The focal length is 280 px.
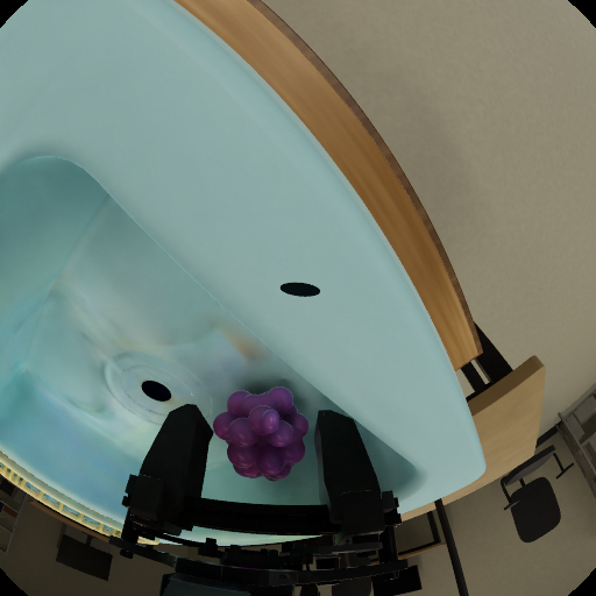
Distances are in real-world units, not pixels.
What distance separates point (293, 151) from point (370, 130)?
0.336 feet

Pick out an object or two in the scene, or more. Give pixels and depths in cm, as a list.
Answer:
- yellow dish rack (101, 519): 12.1 cm
- purple grapes (262, 419): 9.4 cm

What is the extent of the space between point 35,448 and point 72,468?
0.102 feet

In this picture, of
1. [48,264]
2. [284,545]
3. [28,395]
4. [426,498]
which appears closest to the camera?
[48,264]

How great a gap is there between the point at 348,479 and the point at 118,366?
0.402 ft

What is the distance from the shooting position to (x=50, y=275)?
8.0cm

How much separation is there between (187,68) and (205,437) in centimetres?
12.4

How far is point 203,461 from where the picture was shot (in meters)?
0.098

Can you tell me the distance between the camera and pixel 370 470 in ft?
0.259

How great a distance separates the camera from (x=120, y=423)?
0.148 metres

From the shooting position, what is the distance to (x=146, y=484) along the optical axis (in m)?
0.069

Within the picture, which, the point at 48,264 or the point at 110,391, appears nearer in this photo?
the point at 48,264

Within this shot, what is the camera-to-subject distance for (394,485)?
9.4cm

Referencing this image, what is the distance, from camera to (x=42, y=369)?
12.3cm

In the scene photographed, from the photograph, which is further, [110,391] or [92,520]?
[92,520]

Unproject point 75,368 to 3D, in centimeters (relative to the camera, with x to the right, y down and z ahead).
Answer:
(-13.0, 4.1, 12.1)

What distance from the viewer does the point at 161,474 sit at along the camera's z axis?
75 millimetres

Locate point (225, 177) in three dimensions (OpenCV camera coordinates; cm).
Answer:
(-0.8, -1.3, 2.7)
